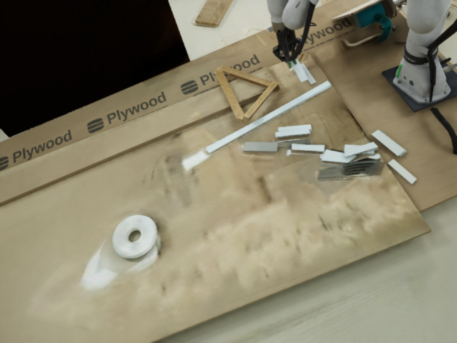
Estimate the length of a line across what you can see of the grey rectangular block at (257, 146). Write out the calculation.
Real size ≈ 13.2 cm
Edge pixels: (244, 146), (277, 147)
Size in the image = √((277 - 244)² + (147 - 146)²) = 33 px
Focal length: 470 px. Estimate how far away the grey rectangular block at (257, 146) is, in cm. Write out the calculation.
Distance from the camera = focal length × real size / size in the image = 470 × 13.2 / 33 = 188.0 cm
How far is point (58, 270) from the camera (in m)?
1.71
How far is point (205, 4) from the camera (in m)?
2.48
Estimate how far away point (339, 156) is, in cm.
172.8
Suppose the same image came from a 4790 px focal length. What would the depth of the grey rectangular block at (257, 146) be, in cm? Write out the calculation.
Distance from the camera = focal length × real size / size in the image = 4790 × 13.2 / 33 = 1916.0 cm
